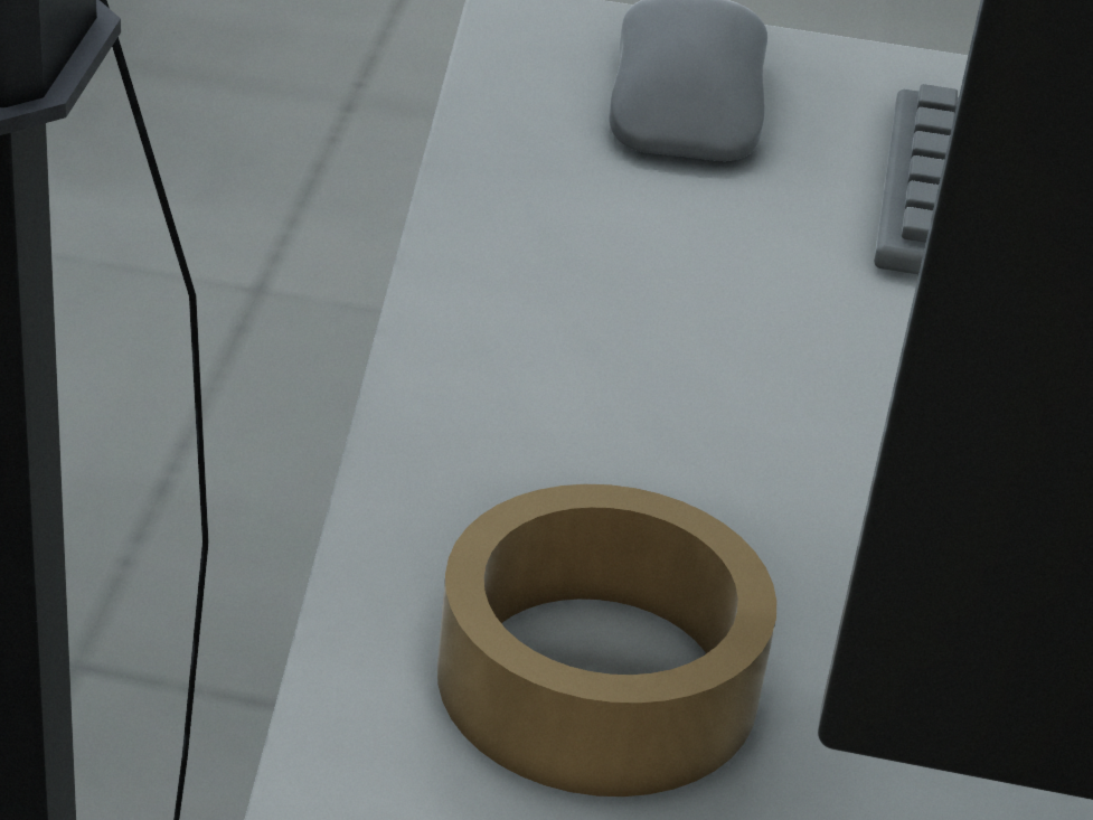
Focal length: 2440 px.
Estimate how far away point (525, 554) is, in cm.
72.0
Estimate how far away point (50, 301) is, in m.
1.230
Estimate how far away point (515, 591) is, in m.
0.728
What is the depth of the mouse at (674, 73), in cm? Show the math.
True span ≈ 5.6 cm
Edge pixels: (618, 67), (762, 83)
Span in the image = sqrt((762 - 618)^2 + (83 - 67)^2) = 145 px
Distance from the camera = focal length * true span / span in the image = 2440 * 5.6 / 145 = 94.2 cm
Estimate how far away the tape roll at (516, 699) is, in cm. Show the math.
True span ≈ 9.1 cm
Edge pixels: (442, 617), (767, 663)
Span in the image = sqrt((767 - 442)^2 + (663 - 617)^2) = 328 px
Distance from the camera = focal length * true span / span in the image = 2440 * 9.1 / 328 = 67.7 cm
